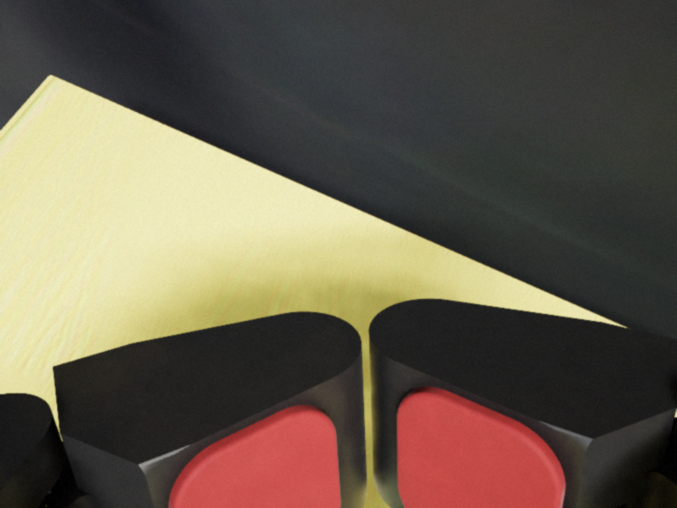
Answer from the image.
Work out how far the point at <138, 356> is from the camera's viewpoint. 10.5 centimeters.
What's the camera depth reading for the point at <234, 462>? 8.6 centimeters.
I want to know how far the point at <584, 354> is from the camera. 9.8 centimeters.
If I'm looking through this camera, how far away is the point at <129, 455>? 8.1 centimeters.
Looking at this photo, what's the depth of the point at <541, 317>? 11.0 centimeters.
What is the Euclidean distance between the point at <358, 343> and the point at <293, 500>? 3.0 centimeters.
